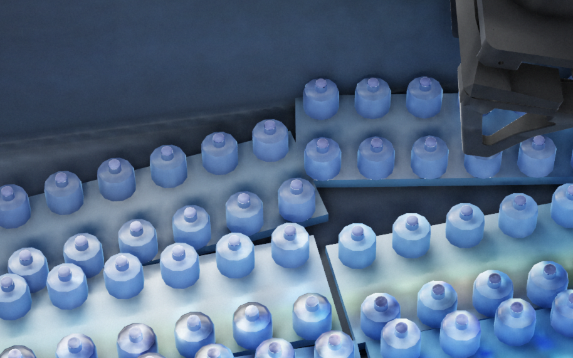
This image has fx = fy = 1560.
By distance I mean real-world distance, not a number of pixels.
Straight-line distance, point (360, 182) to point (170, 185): 9.9 centimeters.
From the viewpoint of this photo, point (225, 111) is 85.1 centimeters away.
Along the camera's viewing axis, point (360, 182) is 81.6 centimeters out.
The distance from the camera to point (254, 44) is 82.2 centimeters.
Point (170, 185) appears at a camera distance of 81.1 centimeters.
